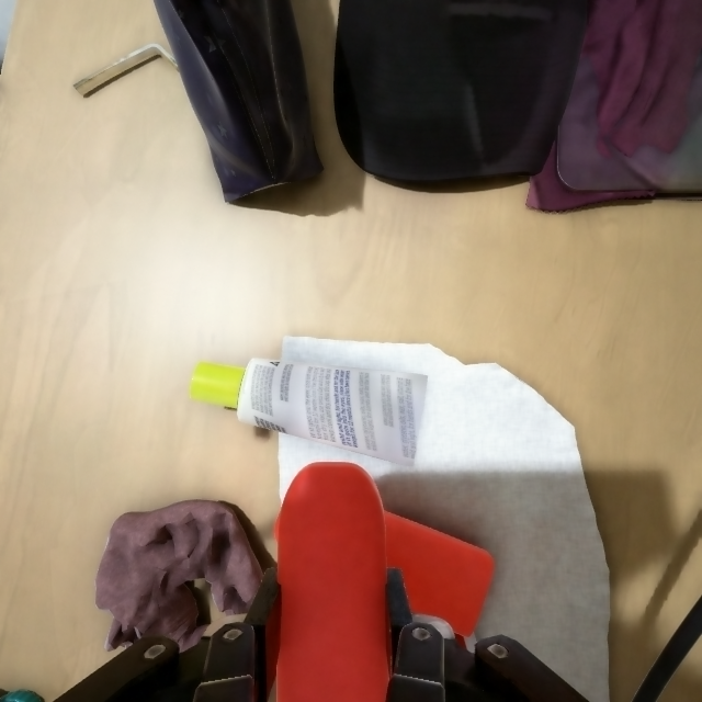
I need to know if the navy blue pouch @ column 255, row 120 is closer than 400 millimeters to the camera. yes
How much distance separates the camera from the white tube @ column 395, row 399 in mm? about 210 millimeters
what is distance between the navy blue pouch @ column 255, row 120 and the surface at column 3, row 195
Answer in mm. about 182 millimeters
Give the depth of the surface at column 302, row 610 relative to the camera. Answer in mm. about 130 millimeters
how much behind the surface at column 192, row 661 is the surface at column 634, row 127
Answer in mm. about 122 millimeters
Could you estimate how far the surface at column 3, row 195 is from the camera in mm? about 232 millimeters
I'd like the distance from the camera to the surface at column 15, row 15. Answer in mm. about 244 millimeters
